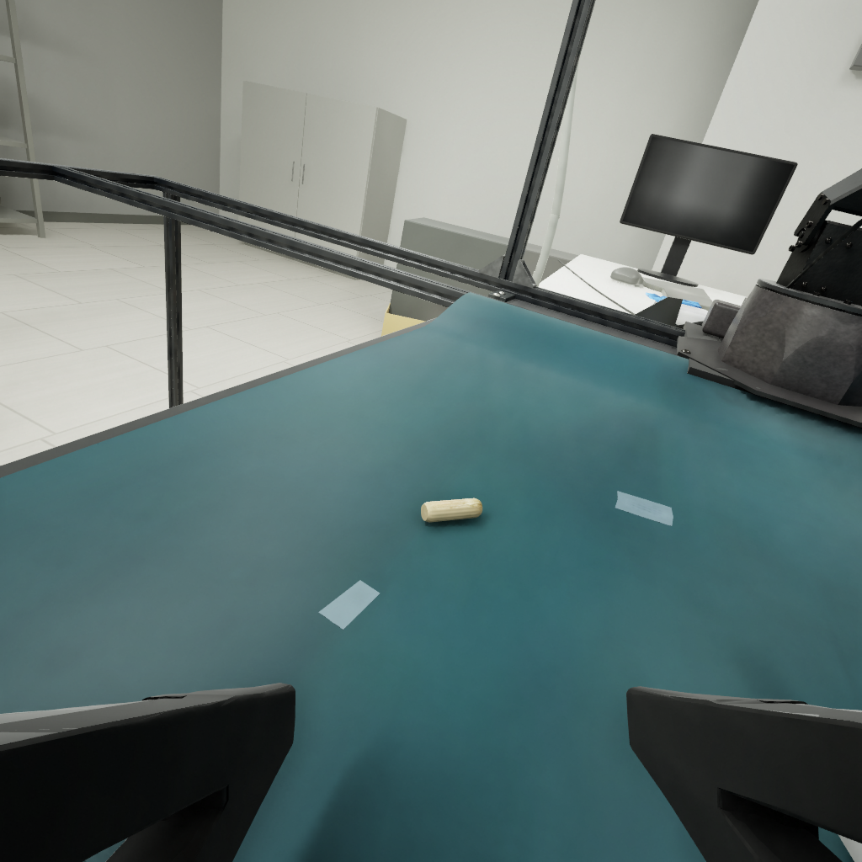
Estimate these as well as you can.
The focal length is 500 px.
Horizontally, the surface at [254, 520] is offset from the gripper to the left.
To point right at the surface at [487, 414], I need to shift 0.029 metres to the right and 0.059 metres up.
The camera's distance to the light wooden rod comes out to 0.195 metres.
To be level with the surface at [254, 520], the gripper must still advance 0.084 metres.
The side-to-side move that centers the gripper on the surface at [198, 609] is 0.071 metres to the left.
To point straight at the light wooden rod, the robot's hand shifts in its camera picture up.
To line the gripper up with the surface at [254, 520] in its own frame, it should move 0.068 metres to the left and 0.017 metres up.
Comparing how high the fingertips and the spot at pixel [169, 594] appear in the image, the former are lower.
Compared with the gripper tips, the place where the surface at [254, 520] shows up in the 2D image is higher.
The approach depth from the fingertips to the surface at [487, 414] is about 0.210 metres.
